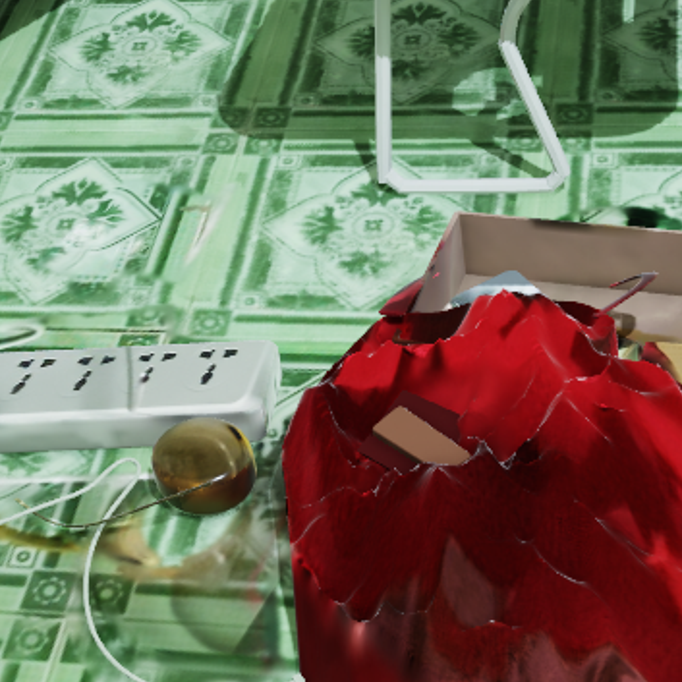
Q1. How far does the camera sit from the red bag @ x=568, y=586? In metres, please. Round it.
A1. Roughly 1.2 metres.

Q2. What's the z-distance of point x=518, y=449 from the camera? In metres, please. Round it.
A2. Roughly 1.3 metres.

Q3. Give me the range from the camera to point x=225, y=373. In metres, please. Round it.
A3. Roughly 1.5 metres.

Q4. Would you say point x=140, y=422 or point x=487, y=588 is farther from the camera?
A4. Point x=140, y=422.

